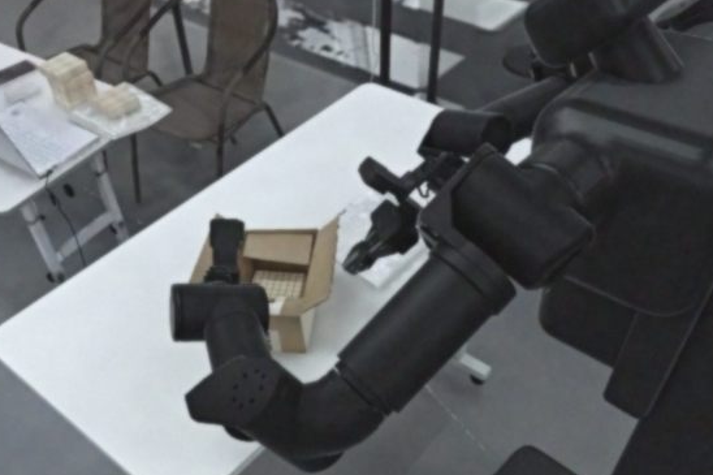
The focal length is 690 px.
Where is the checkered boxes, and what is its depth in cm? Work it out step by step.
Location: (73, 67)
Endpoints: (45, 76), (80, 59)
Span in the image = √((80 - 45)² + (76 - 59)²) = 39 px
Physical span ≈ 11.4 cm
Depth = focal length · physical span / span in the image = 690 · 11.4 / 39 = 201.7 cm
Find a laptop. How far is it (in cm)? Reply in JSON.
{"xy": [31, 130], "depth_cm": 198.5}
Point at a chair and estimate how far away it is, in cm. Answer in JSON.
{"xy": [241, 30], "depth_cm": 258.4}
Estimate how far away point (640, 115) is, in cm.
67.6
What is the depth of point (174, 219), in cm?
154.2
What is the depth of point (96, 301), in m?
1.38
